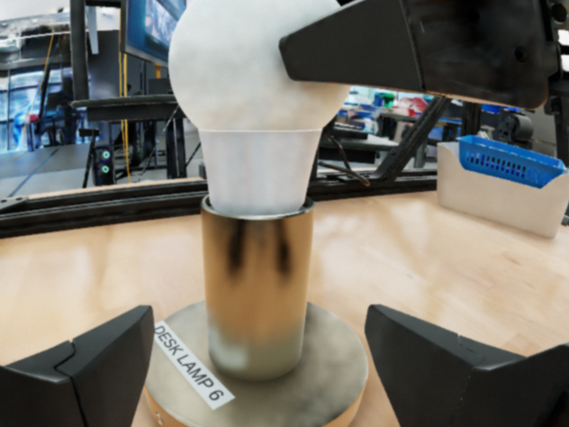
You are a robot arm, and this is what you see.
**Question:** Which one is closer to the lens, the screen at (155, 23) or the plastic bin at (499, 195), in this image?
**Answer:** the plastic bin

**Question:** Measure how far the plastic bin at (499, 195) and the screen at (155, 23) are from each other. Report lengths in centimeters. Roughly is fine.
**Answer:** 97 cm

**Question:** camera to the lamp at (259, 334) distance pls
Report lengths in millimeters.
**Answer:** 114 mm

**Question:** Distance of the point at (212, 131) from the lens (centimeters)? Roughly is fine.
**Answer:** 10 cm

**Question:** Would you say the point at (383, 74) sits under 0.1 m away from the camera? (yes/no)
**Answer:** yes

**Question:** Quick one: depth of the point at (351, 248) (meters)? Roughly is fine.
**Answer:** 0.30 m

